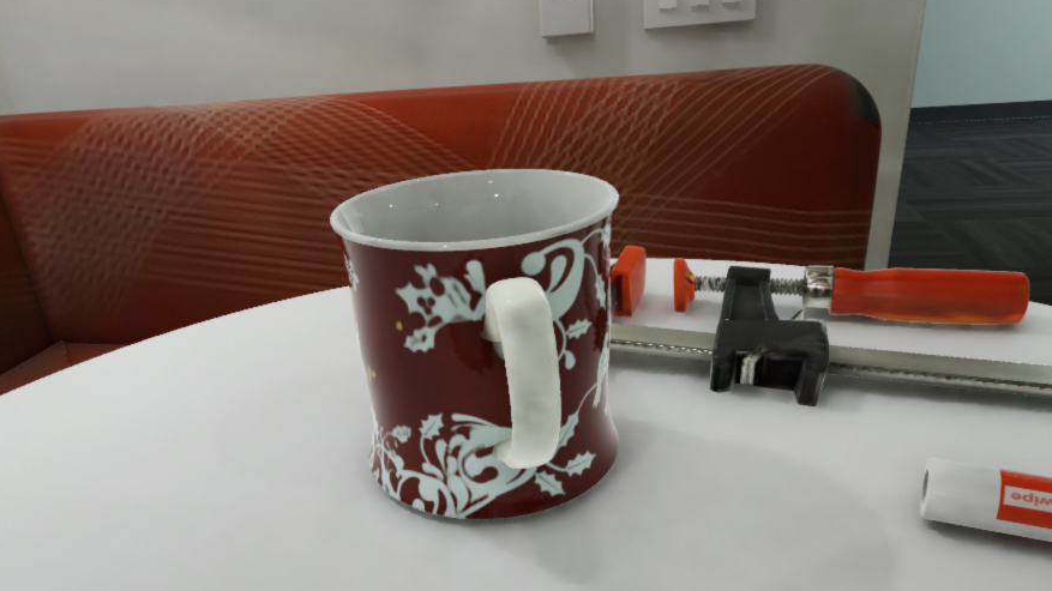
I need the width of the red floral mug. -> The red floral mug: about 7.9 centimeters.
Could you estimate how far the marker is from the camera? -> The marker sits about 21.1 centimeters away.
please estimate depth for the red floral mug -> It's 17.7 centimeters away.
